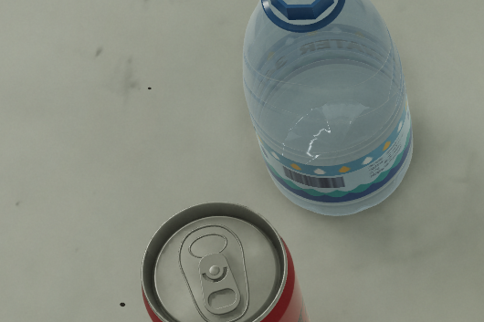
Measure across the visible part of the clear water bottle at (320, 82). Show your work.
Actual size ≈ 6.4 cm
Opposite edges: (245, 97), (401, 66)
Size in the image = √((401 - 245)² + (97 - 66)²) = 159 px
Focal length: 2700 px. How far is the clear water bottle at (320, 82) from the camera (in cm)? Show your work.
Distance = focal length × actual size / size in the image = 2700 × 6.4 / 159 = 108.7 cm
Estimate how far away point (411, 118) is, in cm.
116.6
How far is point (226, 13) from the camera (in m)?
1.196
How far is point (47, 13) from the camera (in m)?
1.204
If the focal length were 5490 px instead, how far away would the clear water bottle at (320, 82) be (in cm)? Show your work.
Distance = focal length × actual size / size in the image = 5490 × 6.4 / 159 = 221.0 cm
